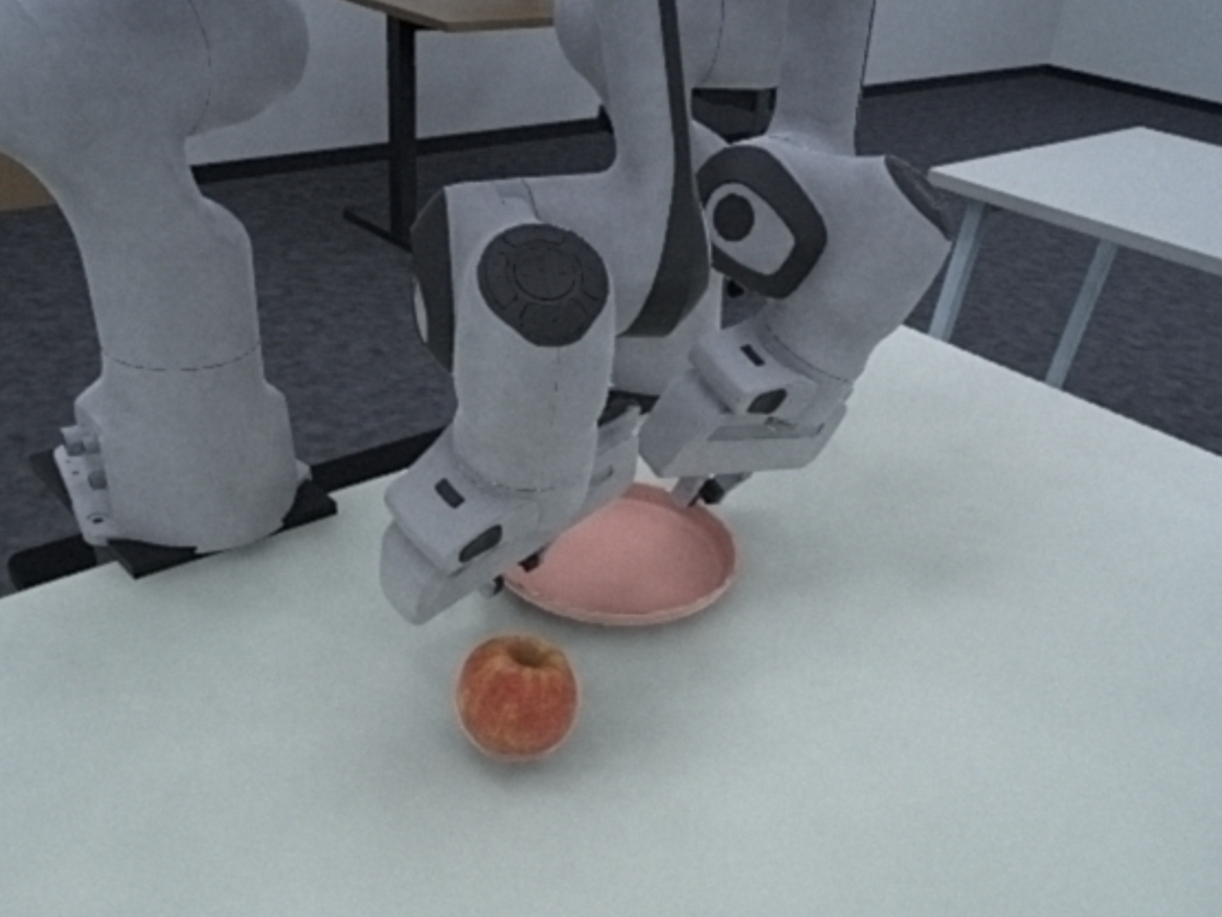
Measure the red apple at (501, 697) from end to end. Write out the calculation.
Physical size ~ 7.6 cm
Edge pixels: (454, 697), (581, 697)
Apparent size = 581 - 454 = 127 px
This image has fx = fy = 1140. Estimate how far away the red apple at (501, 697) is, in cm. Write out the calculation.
Depth = focal length * physical size / apparent size = 1140 * 7.6 / 127 = 68.2 cm
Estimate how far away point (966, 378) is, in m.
1.26
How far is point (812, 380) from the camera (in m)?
0.82
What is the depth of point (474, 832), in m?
0.66
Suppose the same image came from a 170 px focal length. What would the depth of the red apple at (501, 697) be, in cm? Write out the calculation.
Depth = focal length * physical size / apparent size = 170 * 7.6 / 127 = 10.2 cm
